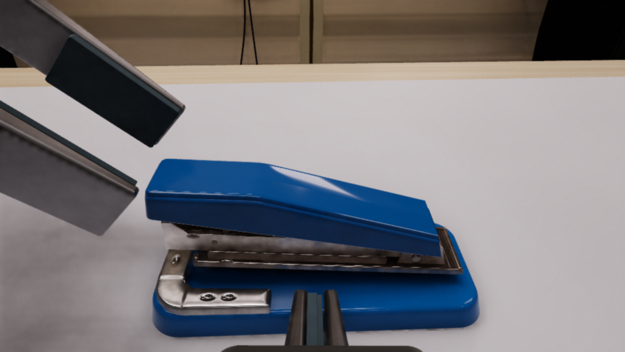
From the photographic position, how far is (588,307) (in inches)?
6.45

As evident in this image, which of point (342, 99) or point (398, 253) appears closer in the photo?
point (398, 253)

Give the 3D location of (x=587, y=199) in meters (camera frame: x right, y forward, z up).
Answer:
(0.157, 0.221, -0.013)

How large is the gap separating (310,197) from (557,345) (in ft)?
0.367

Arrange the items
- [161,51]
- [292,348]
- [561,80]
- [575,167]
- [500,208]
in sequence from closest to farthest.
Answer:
[292,348] < [500,208] < [575,167] < [561,80] < [161,51]

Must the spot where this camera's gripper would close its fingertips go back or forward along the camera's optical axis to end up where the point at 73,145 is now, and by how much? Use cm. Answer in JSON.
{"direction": "back", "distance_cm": 1.9}

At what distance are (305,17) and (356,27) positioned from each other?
0.191 metres

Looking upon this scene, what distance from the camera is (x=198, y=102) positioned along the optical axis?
0.315 m

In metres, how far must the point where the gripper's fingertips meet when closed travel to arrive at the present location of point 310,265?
0.031

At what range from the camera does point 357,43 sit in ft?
4.743

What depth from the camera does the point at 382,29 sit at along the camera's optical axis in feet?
4.668

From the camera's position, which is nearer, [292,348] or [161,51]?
[292,348]

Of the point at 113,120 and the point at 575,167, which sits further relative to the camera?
the point at 575,167

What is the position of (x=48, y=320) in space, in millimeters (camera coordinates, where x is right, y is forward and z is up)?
(-107, 156, -58)

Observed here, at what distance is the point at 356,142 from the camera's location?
0.268 m

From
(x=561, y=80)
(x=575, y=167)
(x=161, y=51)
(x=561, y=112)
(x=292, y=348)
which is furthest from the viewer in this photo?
(x=161, y=51)

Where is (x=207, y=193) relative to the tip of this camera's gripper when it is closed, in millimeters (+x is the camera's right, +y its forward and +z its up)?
(-37, 10, 40)

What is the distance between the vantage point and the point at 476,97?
32.7 cm

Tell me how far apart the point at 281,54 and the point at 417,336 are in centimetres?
140.4

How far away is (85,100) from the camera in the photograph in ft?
0.472

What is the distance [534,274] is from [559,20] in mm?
1381

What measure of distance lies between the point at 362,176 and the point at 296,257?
95mm

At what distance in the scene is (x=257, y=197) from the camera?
5.28 inches

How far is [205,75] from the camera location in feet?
1.363

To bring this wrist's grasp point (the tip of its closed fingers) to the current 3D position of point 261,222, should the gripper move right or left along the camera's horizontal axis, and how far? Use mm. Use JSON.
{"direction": "left", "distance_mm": 19}

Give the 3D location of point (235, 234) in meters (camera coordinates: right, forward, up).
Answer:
(-0.030, 0.152, -0.023)

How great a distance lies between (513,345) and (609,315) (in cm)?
4.8
